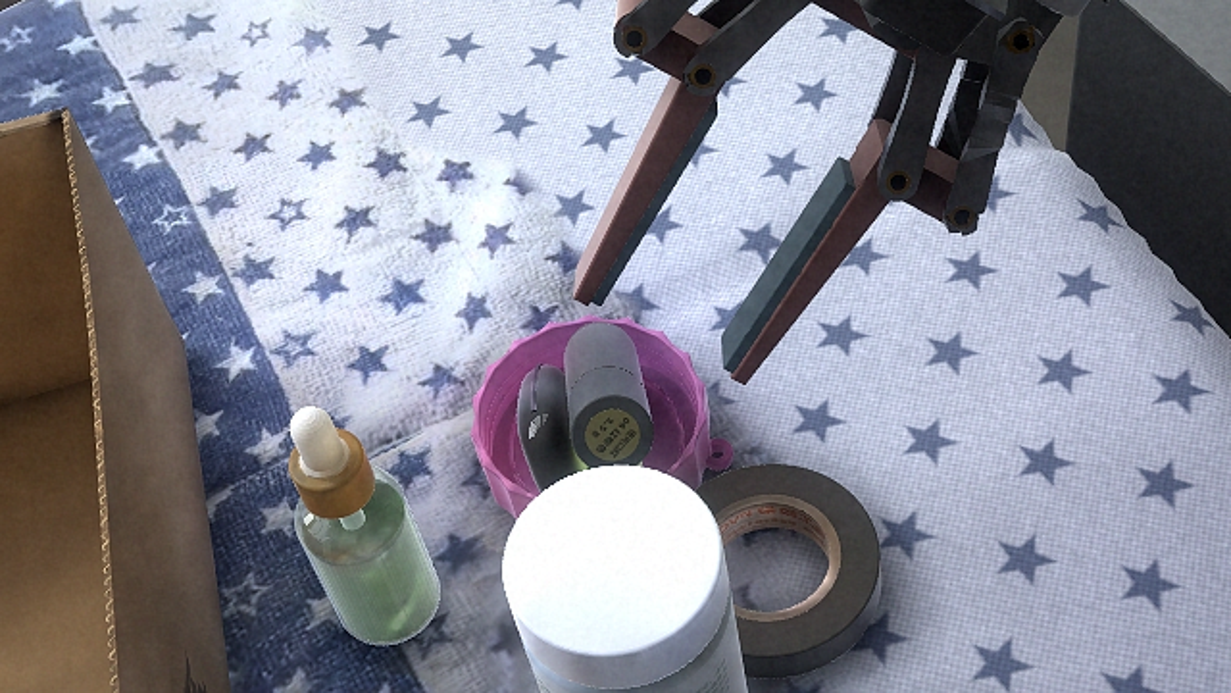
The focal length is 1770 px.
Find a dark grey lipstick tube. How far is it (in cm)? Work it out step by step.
Pixel: (604, 403)
Edge pixels: (567, 397), (645, 390)
Size in pixels = sqrt((645 - 567)^2 + (397 - 390)^2) = 78 px
Real size: about 2.1 cm
Depth = focal length * real size / size in pixels = 1770 * 2.1 / 78 = 47.7 cm
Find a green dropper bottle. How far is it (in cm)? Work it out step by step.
Pixel: (376, 543)
Edge pixels: (321, 583), (422, 538)
Size in pixels = sqrt((422 - 321)^2 + (583 - 538)^2) = 111 px
Real size: about 3.0 cm
Depth = focal length * real size / size in pixels = 1770 * 3.0 / 111 = 47.8 cm
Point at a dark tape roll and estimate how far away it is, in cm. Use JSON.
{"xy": [779, 641], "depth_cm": 46.9}
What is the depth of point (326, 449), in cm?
43.9
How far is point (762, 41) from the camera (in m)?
0.41
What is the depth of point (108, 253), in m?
0.49
